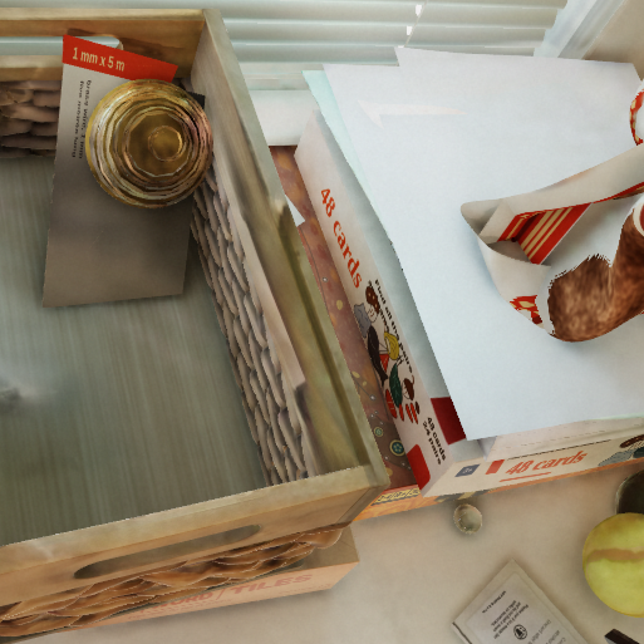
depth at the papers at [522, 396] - 50 centimetres.
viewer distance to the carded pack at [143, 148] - 49 centimetres.
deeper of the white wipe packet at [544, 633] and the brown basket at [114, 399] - The white wipe packet.
